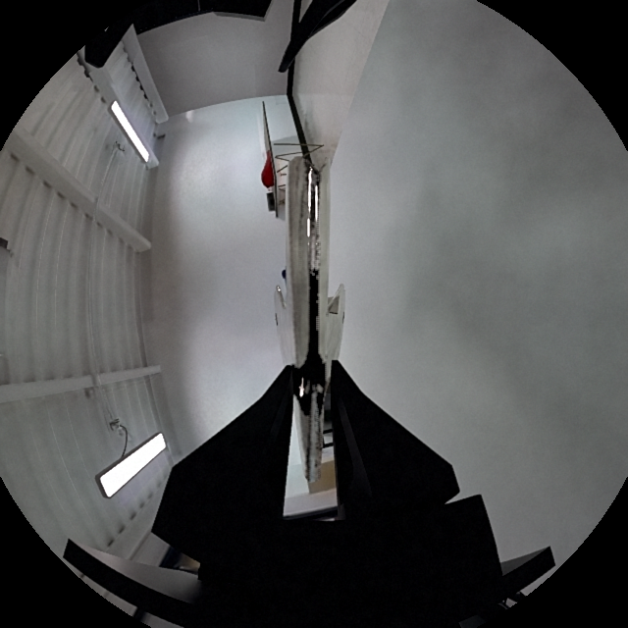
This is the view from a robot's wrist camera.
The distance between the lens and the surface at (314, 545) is 1.2 in.
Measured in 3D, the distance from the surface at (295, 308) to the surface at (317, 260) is 0.8 in.
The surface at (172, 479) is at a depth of 1.5 in.
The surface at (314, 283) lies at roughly 2.7 in from the camera.
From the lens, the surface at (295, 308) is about 3.1 in away.
